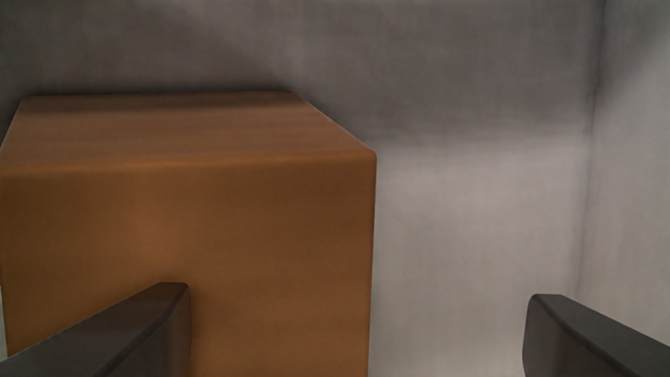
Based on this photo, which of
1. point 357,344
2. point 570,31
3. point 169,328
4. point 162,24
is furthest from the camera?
point 570,31

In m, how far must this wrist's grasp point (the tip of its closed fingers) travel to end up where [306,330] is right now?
0.010

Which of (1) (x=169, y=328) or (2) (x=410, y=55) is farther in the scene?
(2) (x=410, y=55)

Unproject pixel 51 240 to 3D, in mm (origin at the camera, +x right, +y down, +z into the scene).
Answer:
(-36, 7, 101)

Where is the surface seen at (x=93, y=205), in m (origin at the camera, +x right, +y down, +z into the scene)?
(-0.031, 0.002, 0.101)

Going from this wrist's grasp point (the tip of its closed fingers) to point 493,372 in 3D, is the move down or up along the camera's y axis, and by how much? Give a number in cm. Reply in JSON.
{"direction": "down", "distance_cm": 2.4}

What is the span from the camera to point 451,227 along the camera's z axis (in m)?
0.175

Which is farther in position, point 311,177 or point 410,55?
point 410,55

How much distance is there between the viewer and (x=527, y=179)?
176 mm

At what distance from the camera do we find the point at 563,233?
18.3cm

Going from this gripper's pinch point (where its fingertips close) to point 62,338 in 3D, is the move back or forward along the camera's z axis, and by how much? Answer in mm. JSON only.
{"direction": "back", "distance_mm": 27}

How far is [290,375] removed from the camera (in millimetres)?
116

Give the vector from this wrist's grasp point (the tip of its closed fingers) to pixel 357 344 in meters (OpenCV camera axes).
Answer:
(0.000, 0.004, 0.009)

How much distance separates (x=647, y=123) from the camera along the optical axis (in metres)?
0.160

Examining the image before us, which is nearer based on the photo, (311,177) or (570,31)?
(311,177)

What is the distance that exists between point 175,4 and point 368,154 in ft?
0.184

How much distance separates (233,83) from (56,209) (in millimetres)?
59

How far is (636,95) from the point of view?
6.40 inches

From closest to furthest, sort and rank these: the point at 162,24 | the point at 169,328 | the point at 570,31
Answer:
the point at 169,328 → the point at 162,24 → the point at 570,31

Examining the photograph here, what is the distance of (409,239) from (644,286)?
4.9 centimetres

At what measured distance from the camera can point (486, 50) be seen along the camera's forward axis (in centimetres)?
16.5

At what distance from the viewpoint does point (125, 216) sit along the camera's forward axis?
0.103 meters

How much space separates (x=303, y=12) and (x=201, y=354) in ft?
0.231

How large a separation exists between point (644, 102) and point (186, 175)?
0.100 metres

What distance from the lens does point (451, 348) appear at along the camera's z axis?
184 millimetres

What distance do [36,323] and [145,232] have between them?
0.018 m

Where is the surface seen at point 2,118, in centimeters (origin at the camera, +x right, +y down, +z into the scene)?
(-5.9, -1.2, 14.2)
